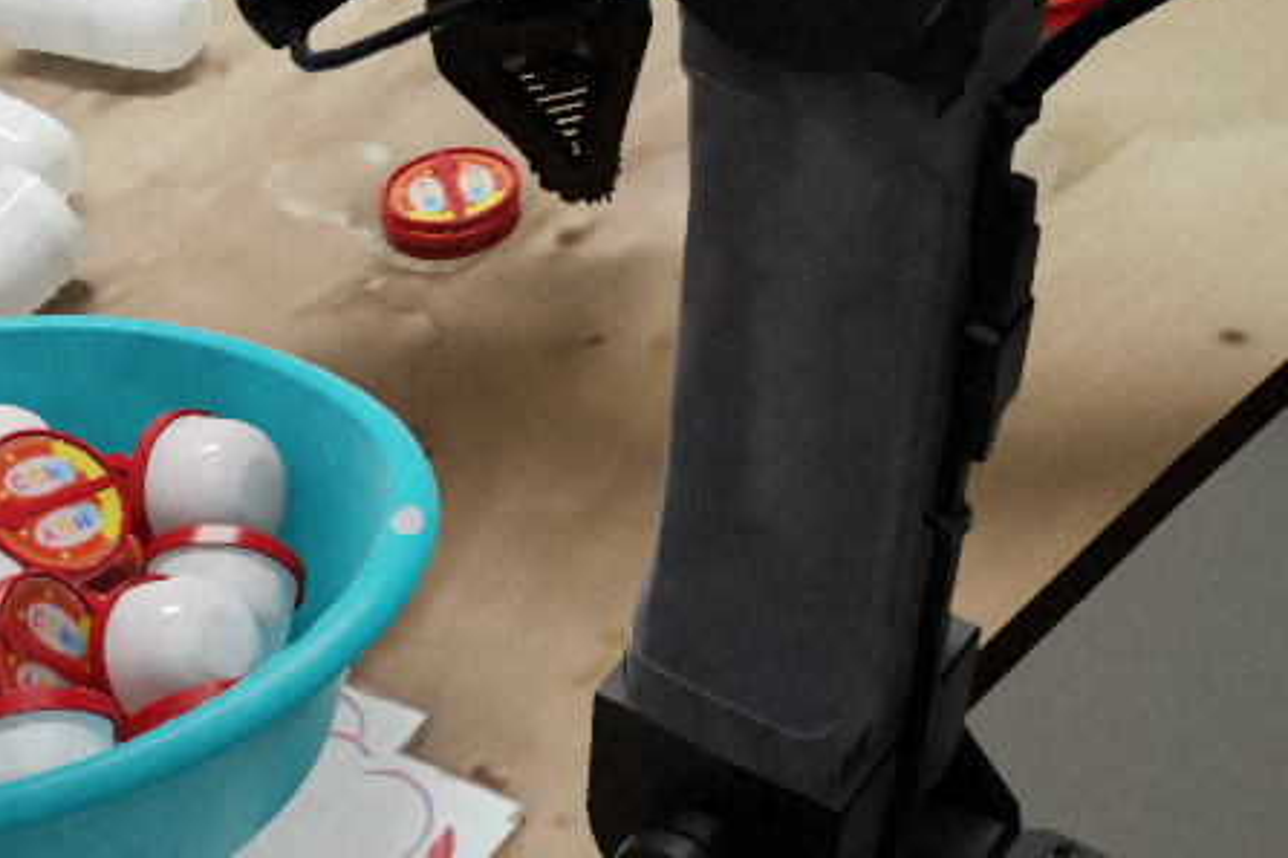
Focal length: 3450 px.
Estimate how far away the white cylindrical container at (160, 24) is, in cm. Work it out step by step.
Actual size ≈ 4.4 cm
Edge pixels: (98, 2), (207, 29)
Size in pixels = sqrt((207 - 98)^2 + (29 - 2)^2) = 112 px
Distance from the camera = focal length * actual size / size in pixels = 3450 * 4.4 / 112 = 135.5 cm
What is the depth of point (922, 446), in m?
0.69
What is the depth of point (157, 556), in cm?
102.1
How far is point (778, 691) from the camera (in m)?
0.73
